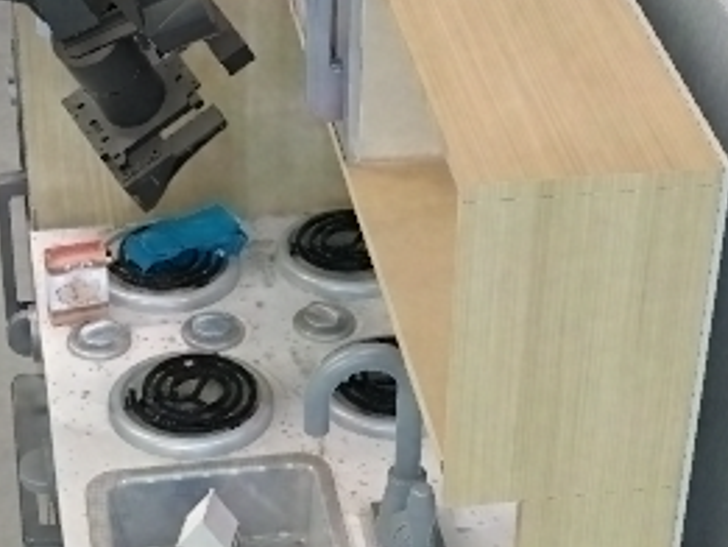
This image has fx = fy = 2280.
Report the depth value at the blue cloth at <149, 252>. A rough figure will do. Write numbers in words. One hundred ninety-seven centimetres.
The tap spout at <405, 420> or point <271, 221>: which one is farther away from the camera? Point <271, 221>.
What is the distance between the camera and point <492, 420>? A rough figure will do. Write numbers in words. One hundred thirty-nine centimetres.
For this image, determine the depth of point <562, 316>. A rough figure will do. Write numbers in words. One hundred thirty-six centimetres.
Between point <82, 121> and point <606, 171>, which is nearer the lens? Point <606, 171>.
Please tell me the depth of point <695, 152> as seen from the camera. A rough figure will do. Write numbers in words. One hundred thirty-three centimetres.
How far does point <587, 341> lie from the point of view of this shot? A rough figure will do. Write numbers in words. One hundred thirty-seven centimetres.
